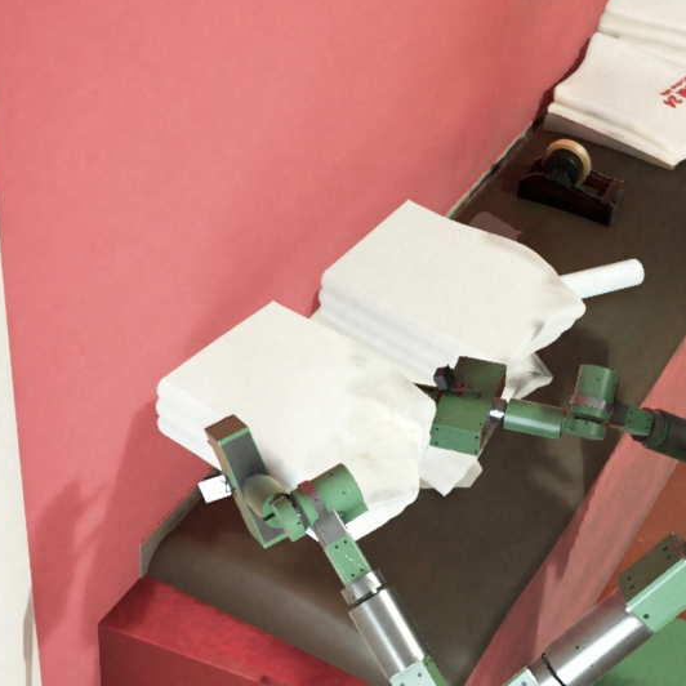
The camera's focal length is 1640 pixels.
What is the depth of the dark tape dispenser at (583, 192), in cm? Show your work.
True span ≈ 19.9 cm
Endpoints: (524, 173), (622, 205)
Span in pixels = √((622 - 524)² + (205 - 173)²) = 103 px
Distance from the camera = focal length × true span / span in pixels = 1640 × 19.9 / 103 = 316.9 cm
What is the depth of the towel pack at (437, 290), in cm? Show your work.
True span ≈ 34.8 cm
Endpoints: (354, 245), (542, 347)
Span in pixels = √((542 - 354)² + (347 - 245)²) = 214 px
Distance from the camera = focal length × true span / span in pixels = 1640 × 34.8 / 214 = 266.7 cm
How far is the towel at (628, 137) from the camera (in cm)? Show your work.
True span ≈ 28.1 cm
Endpoints: (552, 104), (675, 158)
Span in pixels = √((675 - 552)² + (158 - 104)²) = 134 px
Distance from the camera = focal length × true span / span in pixels = 1640 × 28.1 / 134 = 343.9 cm
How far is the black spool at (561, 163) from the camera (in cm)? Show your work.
True span ≈ 7.4 cm
Endpoints: (546, 157), (582, 171)
Span in pixels = √((582 - 546)² + (171 - 157)²) = 39 px
Distance from the camera = focal length × true span / span in pixels = 1640 × 7.4 / 39 = 311.2 cm
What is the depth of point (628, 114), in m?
3.323
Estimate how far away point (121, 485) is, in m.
2.304
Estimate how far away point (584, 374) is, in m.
2.242
